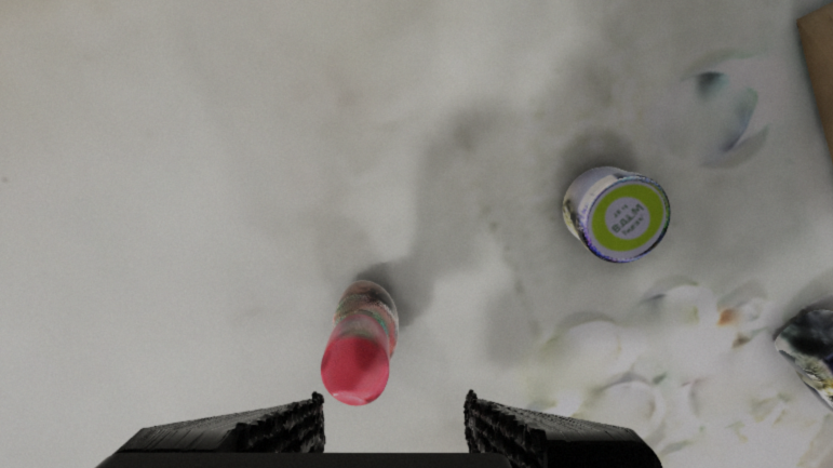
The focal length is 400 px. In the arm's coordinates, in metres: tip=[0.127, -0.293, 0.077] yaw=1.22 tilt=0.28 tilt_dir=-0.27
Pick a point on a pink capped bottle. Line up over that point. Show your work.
Pink capped bottle: pixel (384, 307)
Going straight down, the gripper lands at: (396, 336)
Gap right in the picture: about -0.006 m
Gap up in the picture: about 0.013 m
Picture right, in the arm's axes = (cos(yaw), sin(yaw)) = (cos(1.22), sin(1.22)) = (0.344, 0.939)
Picture up, in the arm's axes = (-sin(yaw), cos(yaw)) = (-0.939, 0.344)
Move = gap right * picture right + gap up * picture up = -0.006 * (0.344, 0.939) + 0.013 * (-0.939, 0.344) = (-0.014, -0.001) m
Goal = tip + move = (0.127, -0.293) + (-0.014, -0.001) = (0.113, -0.294) m
Distance to move = sqrt((-0.014)^2 + (-0.001)^2) = 0.014 m
Lined up before moving (within 0.02 m)? 0.014 < 0.02, so yes
